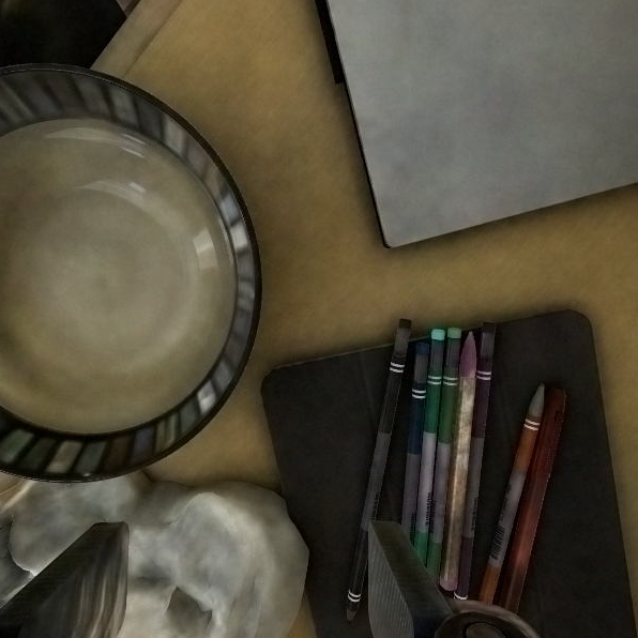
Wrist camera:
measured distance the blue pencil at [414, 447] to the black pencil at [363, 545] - 67 mm
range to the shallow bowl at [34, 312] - 247 mm
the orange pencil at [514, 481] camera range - 259 mm
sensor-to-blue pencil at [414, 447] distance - 254 mm
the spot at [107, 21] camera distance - 280 mm
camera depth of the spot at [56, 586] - 67 mm
